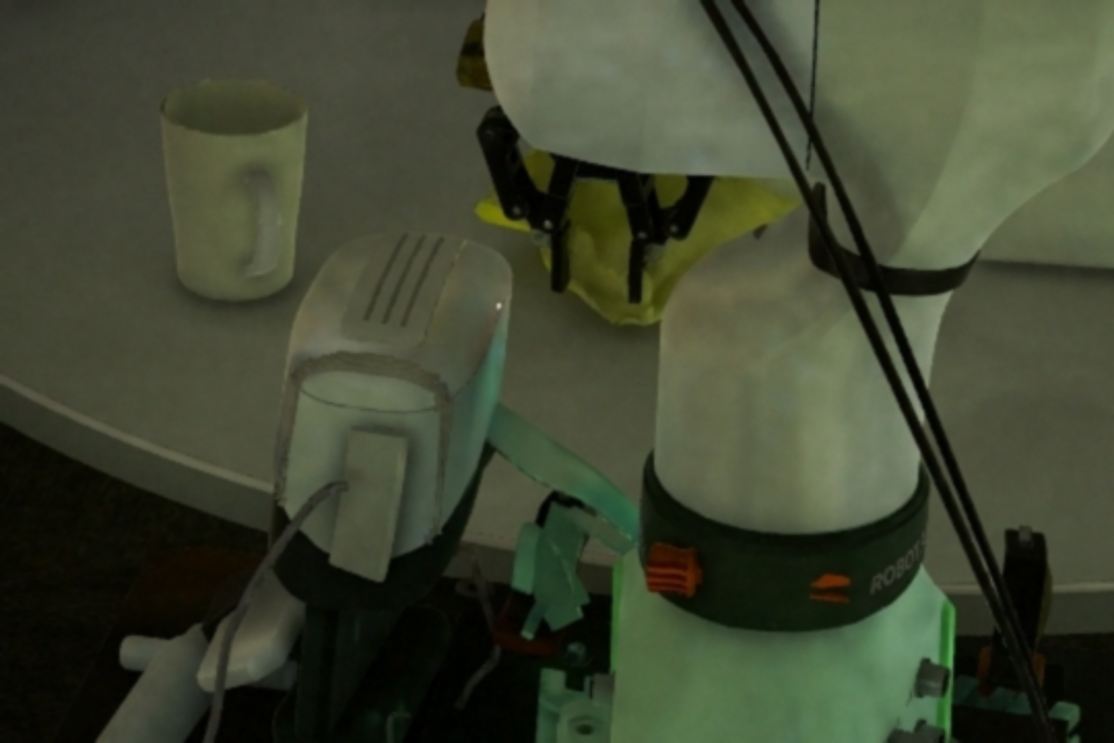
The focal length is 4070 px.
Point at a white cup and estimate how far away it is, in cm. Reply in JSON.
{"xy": [225, 211], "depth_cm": 225.1}
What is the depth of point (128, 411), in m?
2.165
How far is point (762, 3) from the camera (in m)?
1.560
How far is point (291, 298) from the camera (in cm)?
229.3
